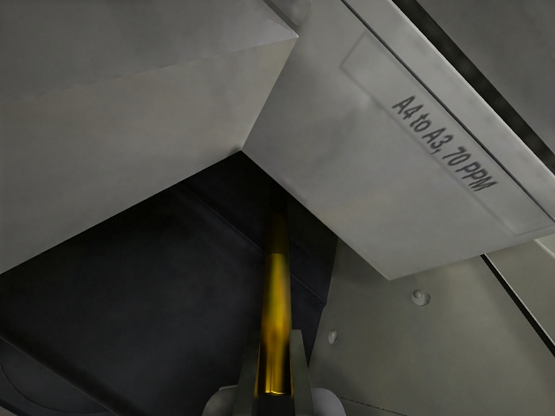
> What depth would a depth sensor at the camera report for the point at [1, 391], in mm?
Roughly 116 mm.
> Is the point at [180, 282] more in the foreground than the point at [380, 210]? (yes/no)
No.
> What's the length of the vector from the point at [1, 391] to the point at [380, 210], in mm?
Roughly 285 mm.
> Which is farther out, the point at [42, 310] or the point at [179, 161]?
The point at [42, 310].
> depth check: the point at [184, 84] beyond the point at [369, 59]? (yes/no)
No.
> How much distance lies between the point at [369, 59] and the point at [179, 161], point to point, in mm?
Roughly 83 mm.
